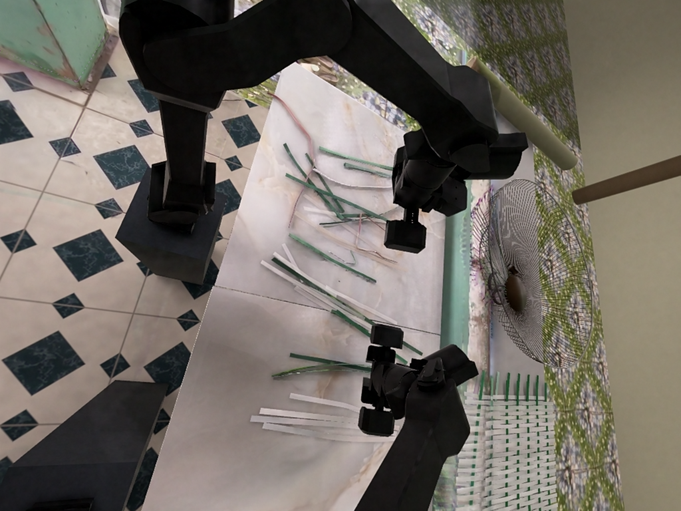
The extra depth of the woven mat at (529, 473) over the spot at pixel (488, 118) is 15.4 in.
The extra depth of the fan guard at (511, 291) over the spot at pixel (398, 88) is 20.0 in.
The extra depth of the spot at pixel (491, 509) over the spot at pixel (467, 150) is 11.6 in.
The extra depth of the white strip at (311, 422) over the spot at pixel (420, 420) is 9.0 in.
